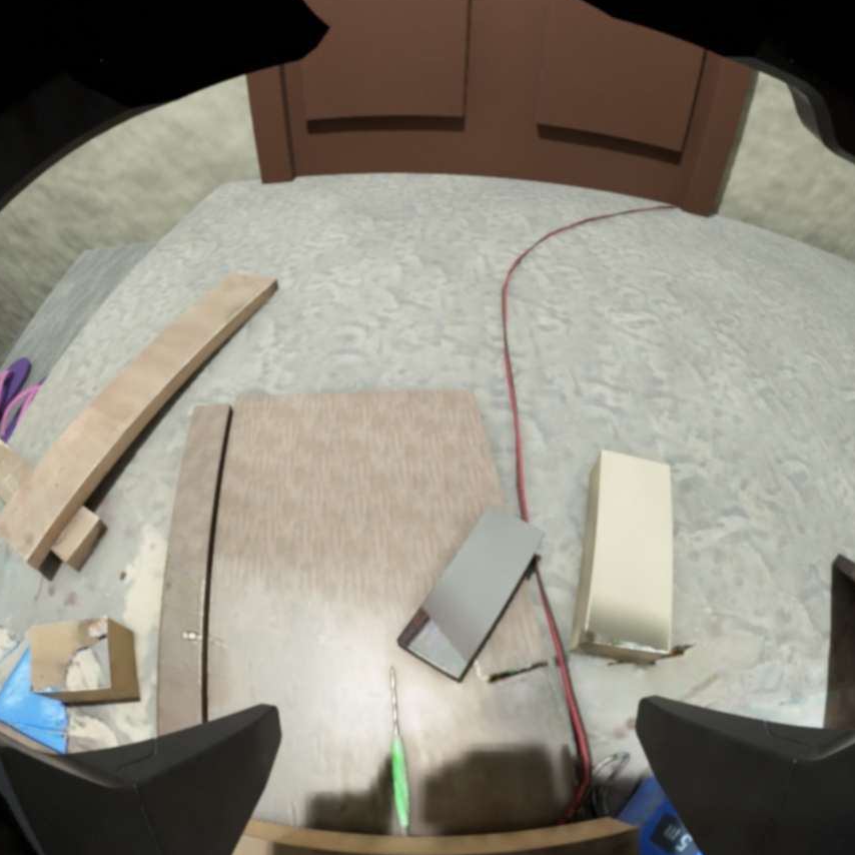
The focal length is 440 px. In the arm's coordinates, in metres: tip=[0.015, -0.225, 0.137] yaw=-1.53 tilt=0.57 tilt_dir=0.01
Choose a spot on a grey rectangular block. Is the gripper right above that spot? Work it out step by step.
Grey rectangular block: pixel (492, 583)
Spot straight below the gripper: (440, 733)
Offset right in the picture ≈ 0.031 m
Offset up in the picture ≈ 0.090 m
Picture right, in the arm's axes = (cos(yaw), sin(yaw)) = (cos(-1.53), sin(-1.53)) = (0.041, -0.999)
Picture up, in the arm's axes = (-sin(yaw), cos(yaw)) = (0.999, 0.041)
Move = offset right × picture right + offset up × picture up = 0.031 × (0.041, -0.999) + 0.090 × (0.999, 0.041) = (0.091, -0.027) m
New position = tip + move = (0.015, -0.225) + (0.091, -0.027) = (0.106, -0.252) m
Distance to move = √(0.091² + (-0.027)²) = 0.095 m
Lined up (within 0.02 m)? 0.095 ≥ 0.02, so no
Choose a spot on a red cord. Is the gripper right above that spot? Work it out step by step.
Red cord: pixel (553, 624)
Spot straight below the gripper: (440, 733)
Offset right in the picture ≈ 0.077 m
Offset up in the picture ≈ 0.071 m
Picture right, in the arm's axes = (cos(yaw), sin(yaw)) = (cos(-1.53), sin(-1.53)) = (0.041, -0.999)
Picture up, in the arm's axes = (-sin(yaw), cos(yaw)) = (0.999, 0.041)
Move = offset right × picture right + offset up × picture up = 0.077 × (0.041, -0.999) + 0.071 × (0.999, 0.041) = (0.074, -0.074) m
New position = tip + move = (0.015, -0.225) + (0.074, -0.074) = (0.089, -0.299) m
Distance to move = √(0.074² + (-0.074)²) = 0.105 m
Lined up (within 0.02 m)? 0.105 ≥ 0.02, so no
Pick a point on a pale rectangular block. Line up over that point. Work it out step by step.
Pale rectangular block: pixel (619, 530)
Spot straight below the gripper: (440, 733)
Offset right in the picture ≈ 0.123 m
Offset up in the picture ≈ 0.125 m
Picture right, in the arm's axes = (cos(yaw), sin(yaw)) = (cos(-1.53), sin(-1.53)) = (0.041, -0.999)
Picture up, in the arm's axes = (-sin(yaw), cos(yaw)) = (0.999, 0.041)
Move = offset right × picture right + offset up × picture up = 0.123 × (0.041, -0.999) + 0.125 × (0.999, 0.041) = (0.130, -0.118) m
New position = tip + move = (0.015, -0.225) + (0.130, -0.118) = (0.145, -0.343) m
Distance to move = √(0.130² + (-0.118)²) = 0.176 m
Already lined up (within 0.02 m)? 0.176 ≥ 0.02, so no
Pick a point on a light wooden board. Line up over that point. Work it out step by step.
Light wooden board: pixel (93, 448)
Spot straight below the gripper: (440, 733)
Offset right in the picture ≈ -0.311 m
Offset up in the picture ≈ 0.185 m
Picture right, in the arm's axes = (cos(yaw), sin(yaw)) = (cos(-1.53), sin(-1.53)) = (0.041, -0.999)
Picture up, in the arm's axes = (-sin(yaw), cos(yaw)) = (0.999, 0.041)
Move = offset right × picture right + offset up × picture up = -0.311 × (0.041, -0.999) + 0.185 × (0.999, 0.041) = (0.172, 0.318) m
New position = tip + move = (0.015, -0.225) + (0.172, 0.318) = (0.187, 0.093) m
Distance to move = √(0.172² + 0.318²) = 0.362 m
Already lined up (within 0.02 m)? 0.362 ≥ 0.02, so no
